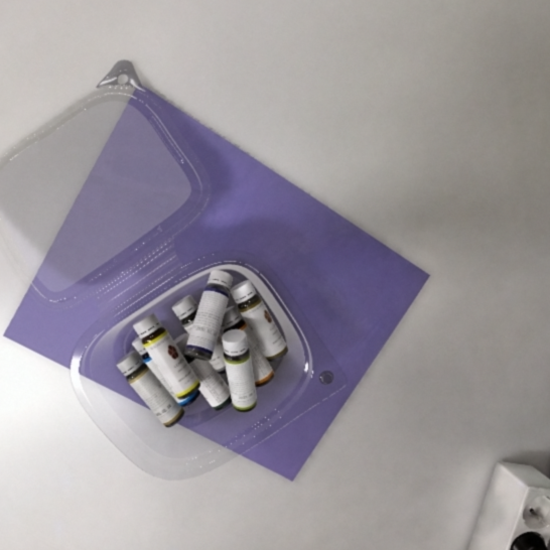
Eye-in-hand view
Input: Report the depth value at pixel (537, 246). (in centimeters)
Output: About 39.5cm.
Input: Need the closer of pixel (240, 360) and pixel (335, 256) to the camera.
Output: Pixel (240, 360).
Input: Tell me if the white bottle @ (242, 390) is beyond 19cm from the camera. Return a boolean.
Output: True
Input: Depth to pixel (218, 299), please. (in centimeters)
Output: About 30.3cm.
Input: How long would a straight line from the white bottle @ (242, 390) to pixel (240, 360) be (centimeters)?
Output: About 3.3cm.
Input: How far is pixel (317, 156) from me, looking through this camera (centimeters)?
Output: About 34.2cm.
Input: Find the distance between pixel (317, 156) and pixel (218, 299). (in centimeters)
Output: About 16.3cm.
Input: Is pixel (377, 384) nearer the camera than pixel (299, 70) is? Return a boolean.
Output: False
